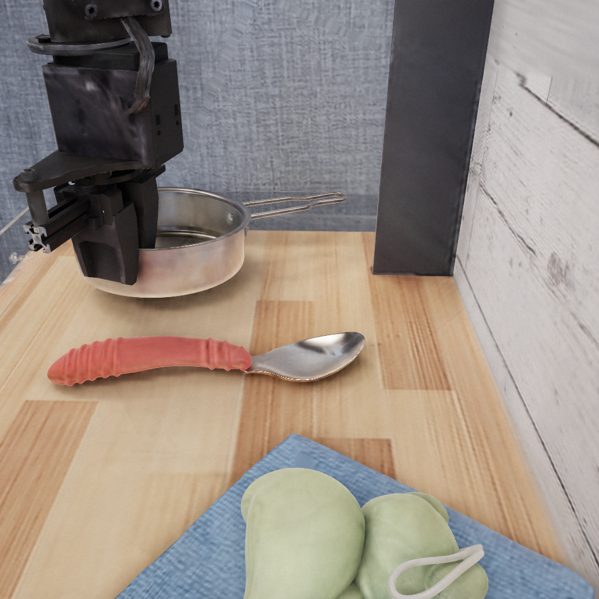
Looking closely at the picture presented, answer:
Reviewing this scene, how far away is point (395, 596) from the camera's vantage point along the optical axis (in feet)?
0.484

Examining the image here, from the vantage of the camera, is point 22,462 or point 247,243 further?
point 247,243

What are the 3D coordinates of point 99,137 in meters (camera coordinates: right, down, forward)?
(-0.081, -0.065, 0.260)

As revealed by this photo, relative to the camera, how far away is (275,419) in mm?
263

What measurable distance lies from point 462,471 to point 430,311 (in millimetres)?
113

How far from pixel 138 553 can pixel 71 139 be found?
0.536 ft

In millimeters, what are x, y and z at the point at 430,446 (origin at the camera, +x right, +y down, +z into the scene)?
(51, 57, 250)

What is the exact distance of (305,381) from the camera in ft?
0.913

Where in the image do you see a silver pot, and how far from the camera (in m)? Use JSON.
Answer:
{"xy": [192, 230], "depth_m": 0.392}

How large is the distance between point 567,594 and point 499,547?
22 mm

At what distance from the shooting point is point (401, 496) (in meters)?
0.182

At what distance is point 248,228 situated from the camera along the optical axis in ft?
1.166

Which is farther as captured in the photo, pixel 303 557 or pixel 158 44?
pixel 158 44

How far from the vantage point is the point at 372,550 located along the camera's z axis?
0.548ft

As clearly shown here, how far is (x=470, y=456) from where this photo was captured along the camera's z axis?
0.246 m

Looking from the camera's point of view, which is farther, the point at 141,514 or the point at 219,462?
the point at 219,462

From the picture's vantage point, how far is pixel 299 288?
0.356 metres

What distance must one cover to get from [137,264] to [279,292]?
8.3cm

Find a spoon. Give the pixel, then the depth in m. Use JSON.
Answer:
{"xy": [203, 353], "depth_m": 0.278}
